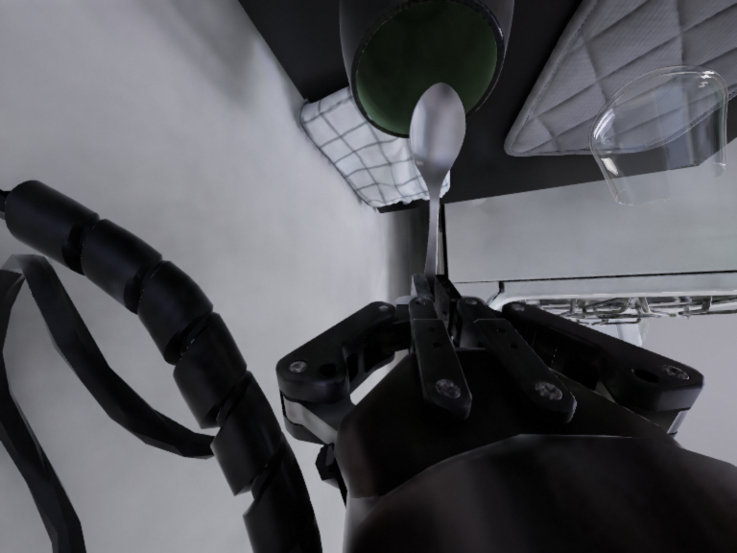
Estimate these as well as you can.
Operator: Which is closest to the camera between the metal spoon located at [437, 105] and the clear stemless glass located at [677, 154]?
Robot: The metal spoon.
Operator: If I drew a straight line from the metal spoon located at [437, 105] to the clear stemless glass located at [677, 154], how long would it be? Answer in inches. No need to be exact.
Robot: 9 in.
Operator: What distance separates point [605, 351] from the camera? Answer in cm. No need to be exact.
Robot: 9 cm.
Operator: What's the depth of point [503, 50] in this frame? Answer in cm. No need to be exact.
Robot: 14 cm.
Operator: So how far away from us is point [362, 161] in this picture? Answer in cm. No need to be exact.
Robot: 37 cm.
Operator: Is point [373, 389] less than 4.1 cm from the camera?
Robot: No.
